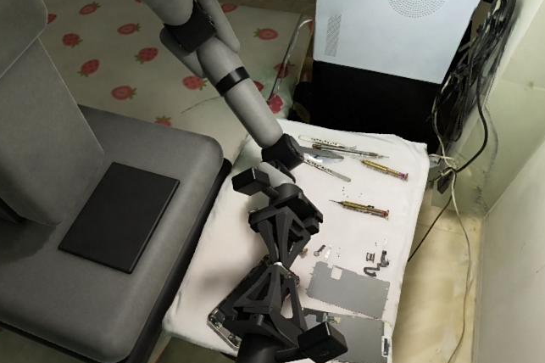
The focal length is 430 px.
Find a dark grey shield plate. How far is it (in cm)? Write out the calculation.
Position in the image: (373, 299)
Edges: (311, 279), (386, 302)
Span in the image = √((386 - 311)² + (302 - 279)²) = 78 px
Physical span ≈ 12.9 cm
Depth = focal length × physical span / span in the image = 430 × 12.9 / 78 = 71.1 cm
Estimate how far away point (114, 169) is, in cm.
84.2
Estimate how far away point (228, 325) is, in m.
0.536
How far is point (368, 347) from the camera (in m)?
0.684
